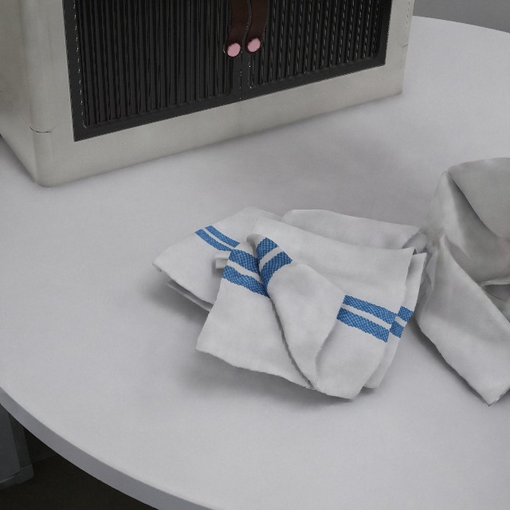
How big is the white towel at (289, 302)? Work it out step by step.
Actual size ≈ 15.1 cm
Edges: (219, 287), (403, 327)
Size in the image = √((403 - 219)² + (327 - 287)²) = 188 px
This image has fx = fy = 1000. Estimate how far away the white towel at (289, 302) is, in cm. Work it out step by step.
Distance = focal length × actual size / size in the image = 1000 × 15.1 / 188 = 80.3 cm
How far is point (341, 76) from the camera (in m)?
1.154
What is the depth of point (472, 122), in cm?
117.1
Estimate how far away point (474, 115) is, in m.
1.184
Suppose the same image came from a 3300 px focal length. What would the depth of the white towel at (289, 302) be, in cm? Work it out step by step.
Distance = focal length × actual size / size in the image = 3300 × 15.1 / 188 = 265.1 cm
